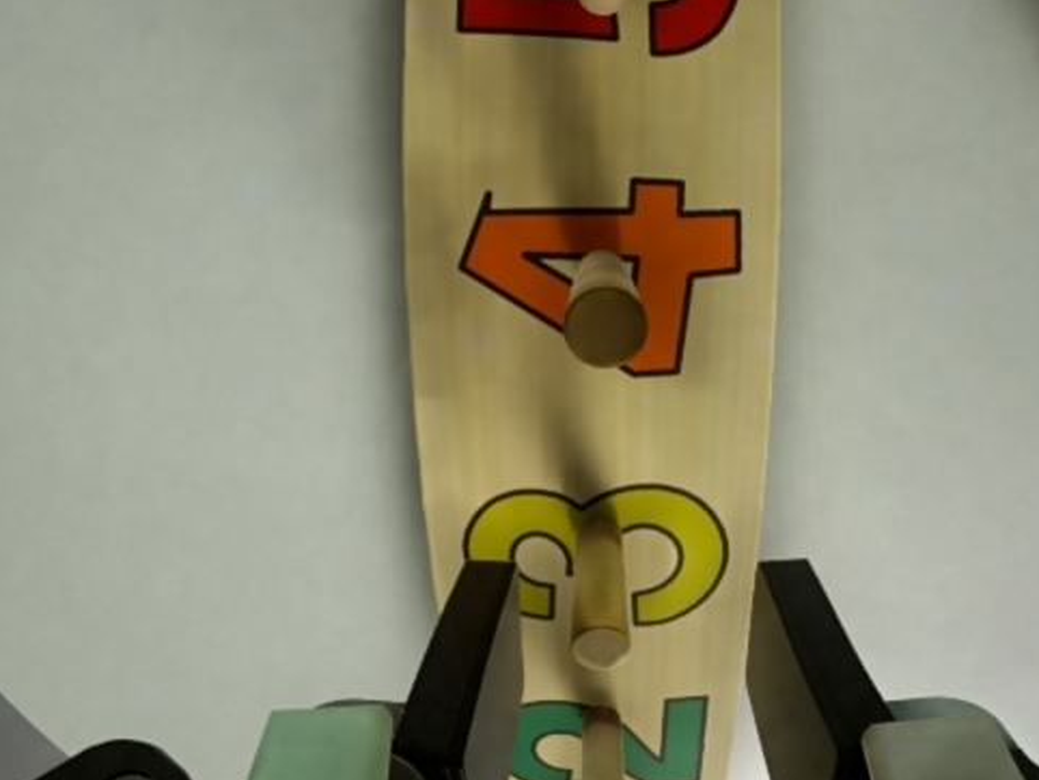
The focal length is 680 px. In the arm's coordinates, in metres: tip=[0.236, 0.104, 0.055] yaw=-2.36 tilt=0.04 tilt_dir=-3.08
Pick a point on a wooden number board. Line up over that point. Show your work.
Wooden number board: at (611, 156)
Where the gripper would land: (631, 551)
Error right in the picture ≈ -0.003 m
Error up in the picture ≈ 0.061 m
Picture right, in the arm's axes = (cos(yaw), sin(yaw)) = (cos(-2.36), sin(-2.36)) = (-0.710, -0.704)
Picture up, in the arm's axes = (-sin(yaw), cos(yaw)) = (0.704, -0.710)
Move = error right × picture right + error up × picture up = -0.003 × (-0.710, -0.704) + 0.061 × (0.704, -0.710) = (0.045, -0.041) m
Goal = tip + move = (0.236, 0.104) + (0.045, -0.041) = (0.281, 0.063) m
Length of the move = √(0.045² + (-0.041)²) = 0.061 m
Lined up to begin with (within 0.02 m)? 0.061 ≥ 0.02, so no
